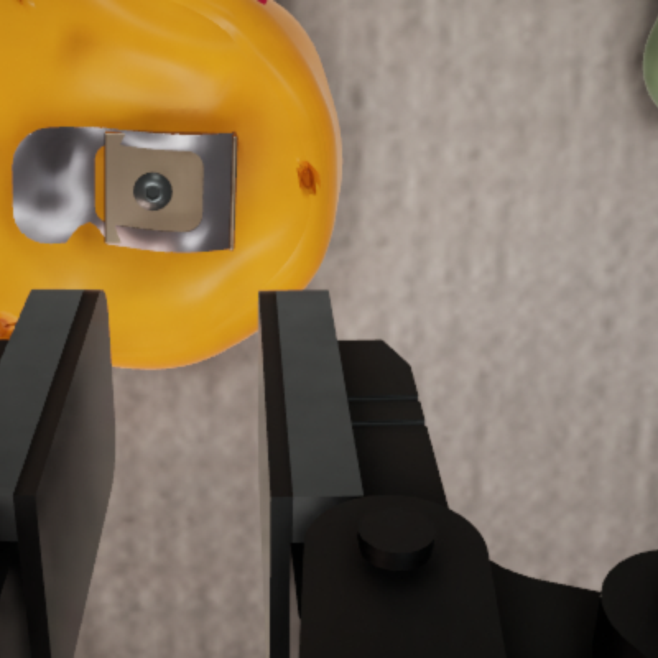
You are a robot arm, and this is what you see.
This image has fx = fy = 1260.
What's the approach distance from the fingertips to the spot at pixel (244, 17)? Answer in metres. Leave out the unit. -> 0.086
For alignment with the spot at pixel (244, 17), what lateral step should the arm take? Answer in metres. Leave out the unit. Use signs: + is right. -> +0.005
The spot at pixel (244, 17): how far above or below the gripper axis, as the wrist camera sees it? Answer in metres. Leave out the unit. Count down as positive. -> -0.017
